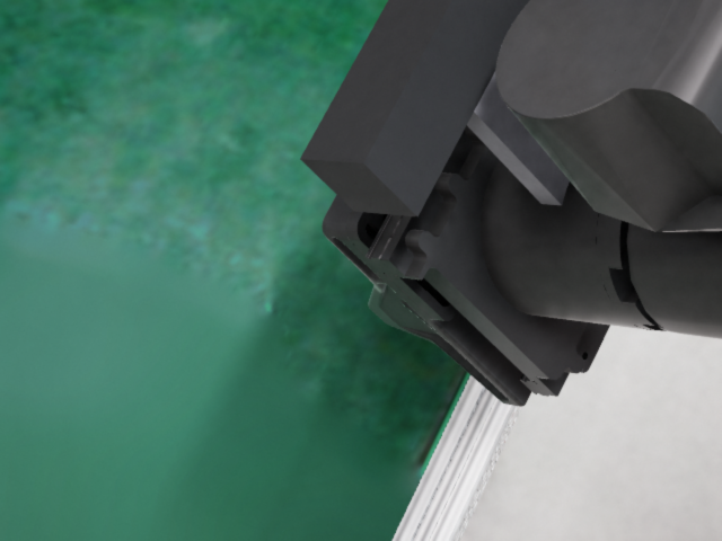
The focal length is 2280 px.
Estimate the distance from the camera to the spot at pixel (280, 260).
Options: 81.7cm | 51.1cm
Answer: 81.7cm
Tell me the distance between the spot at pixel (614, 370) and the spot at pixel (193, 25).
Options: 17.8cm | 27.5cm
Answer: 27.5cm
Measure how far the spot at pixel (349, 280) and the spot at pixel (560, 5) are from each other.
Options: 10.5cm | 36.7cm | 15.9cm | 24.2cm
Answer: 24.2cm
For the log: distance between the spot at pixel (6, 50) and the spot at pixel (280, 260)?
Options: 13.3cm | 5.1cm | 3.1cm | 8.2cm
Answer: 13.3cm
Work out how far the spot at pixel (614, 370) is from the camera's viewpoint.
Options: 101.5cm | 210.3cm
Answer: 101.5cm
